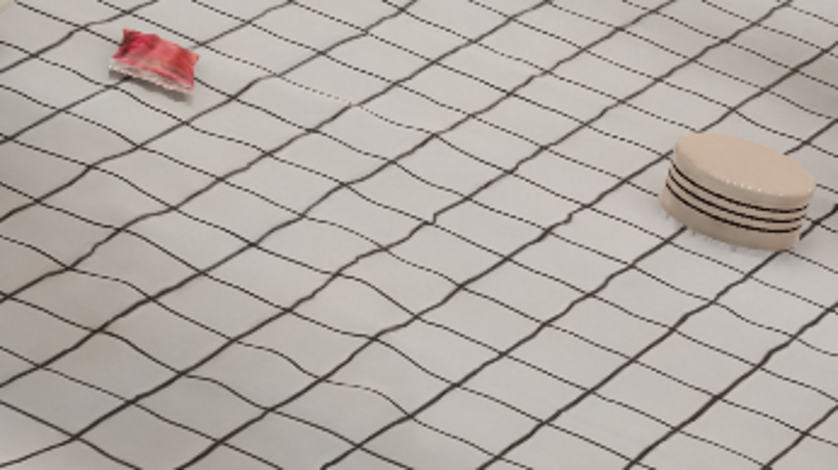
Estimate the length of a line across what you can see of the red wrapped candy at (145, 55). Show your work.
True size ~ 3.4 cm
Opposite edges: (118, 46), (193, 71)
Size in pixels = sqrt((193 - 118)**2 + (71 - 46)**2) = 79 px
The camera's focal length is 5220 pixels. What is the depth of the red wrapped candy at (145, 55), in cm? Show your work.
Distance from the camera = focal length * true size / size in pixels = 5220 * 3.4 / 79 = 224.7 cm
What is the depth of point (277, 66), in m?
2.290
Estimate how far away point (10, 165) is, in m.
2.093
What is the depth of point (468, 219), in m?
2.176
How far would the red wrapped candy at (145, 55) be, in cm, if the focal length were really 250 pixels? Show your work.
Distance from the camera = focal length * true size / size in pixels = 250 * 3.4 / 79 = 10.8 cm
